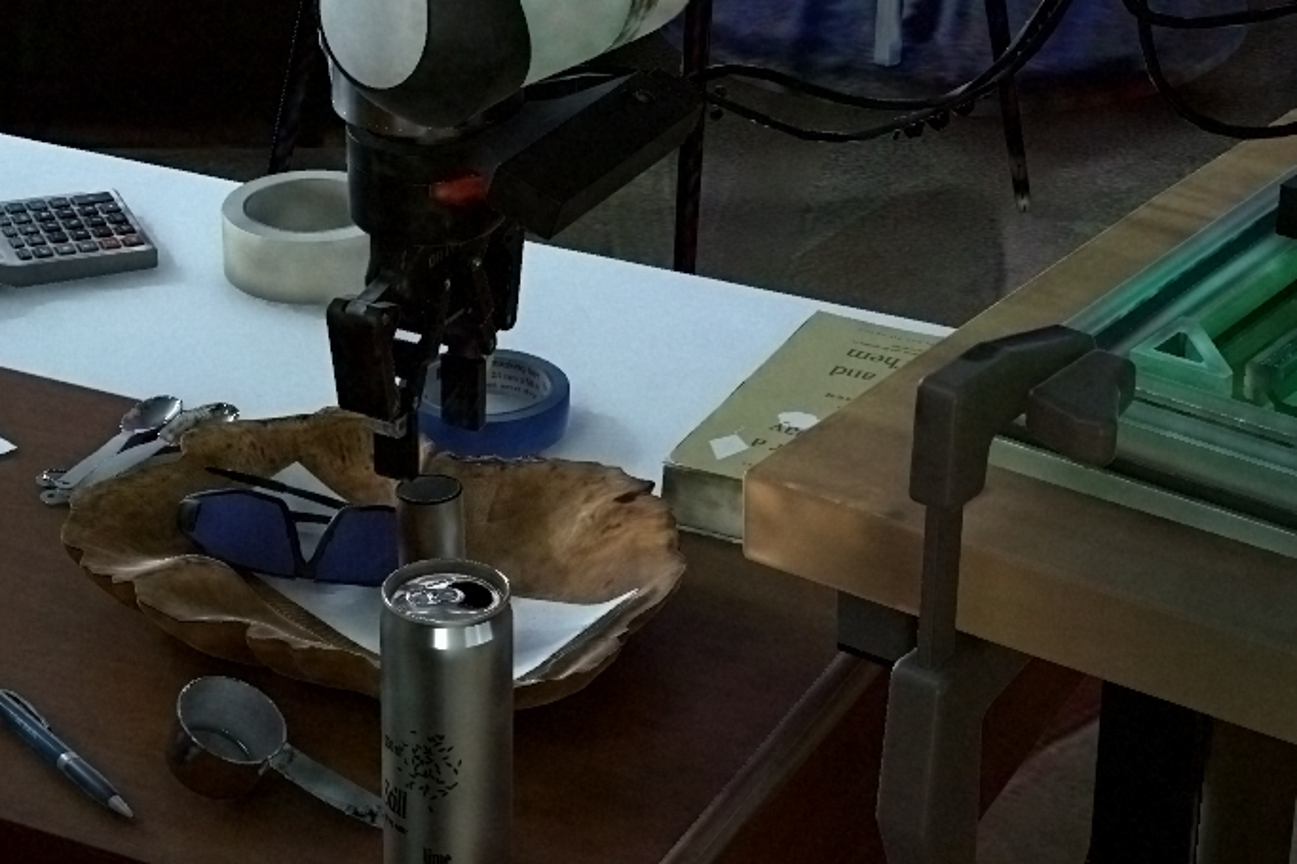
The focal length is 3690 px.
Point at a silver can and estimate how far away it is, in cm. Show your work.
Position in the image: (433, 863)
Edge pixels: (382, 744), (512, 744)
Span in the image = 512 - 382 = 130 px
Actual span: about 5.6 cm
Distance from the camera = focal length * actual span / span in the image = 3690 * 5.6 / 130 = 159.0 cm
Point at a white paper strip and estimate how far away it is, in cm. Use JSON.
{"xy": [557, 629], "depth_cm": 178.8}
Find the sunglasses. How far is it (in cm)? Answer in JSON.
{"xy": [356, 542], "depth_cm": 183.8}
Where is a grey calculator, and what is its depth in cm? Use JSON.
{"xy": [19, 242], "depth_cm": 222.8}
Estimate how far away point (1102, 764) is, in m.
1.611
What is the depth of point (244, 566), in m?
1.845
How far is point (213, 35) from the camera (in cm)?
339.1
